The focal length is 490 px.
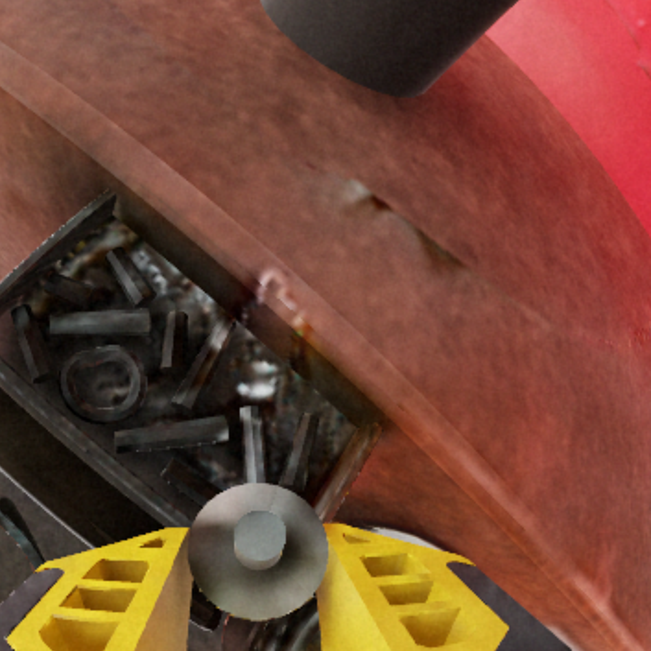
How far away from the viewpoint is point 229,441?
0.17 metres

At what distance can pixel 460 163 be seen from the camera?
263 millimetres

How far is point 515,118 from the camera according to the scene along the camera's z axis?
33.7 cm

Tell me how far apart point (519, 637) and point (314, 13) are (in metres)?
0.26

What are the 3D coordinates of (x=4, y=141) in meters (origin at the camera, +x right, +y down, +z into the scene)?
(-0.140, -0.090, 0.178)

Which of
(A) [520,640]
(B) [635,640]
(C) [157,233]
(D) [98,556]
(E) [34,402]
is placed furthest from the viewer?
(B) [635,640]

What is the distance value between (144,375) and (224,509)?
8.0 cm

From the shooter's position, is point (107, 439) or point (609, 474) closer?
point (107, 439)

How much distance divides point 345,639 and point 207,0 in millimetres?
273

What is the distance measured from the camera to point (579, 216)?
335 mm

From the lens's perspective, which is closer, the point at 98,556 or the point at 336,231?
the point at 98,556

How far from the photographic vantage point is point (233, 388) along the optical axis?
18.3 centimetres

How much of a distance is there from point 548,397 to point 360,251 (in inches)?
4.93

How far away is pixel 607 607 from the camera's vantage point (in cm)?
22.0

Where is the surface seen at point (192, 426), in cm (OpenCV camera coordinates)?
(-4.5, 3.4, 16.0)

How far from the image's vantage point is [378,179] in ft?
0.72

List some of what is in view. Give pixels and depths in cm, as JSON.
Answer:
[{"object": "short grey bar", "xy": [107, 323], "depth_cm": 15.7}, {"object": "small filter", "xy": [266, 541], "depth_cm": 8.3}, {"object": "dark metal ring", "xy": [131, 404], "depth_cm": 15.4}]

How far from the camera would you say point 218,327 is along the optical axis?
0.591 ft
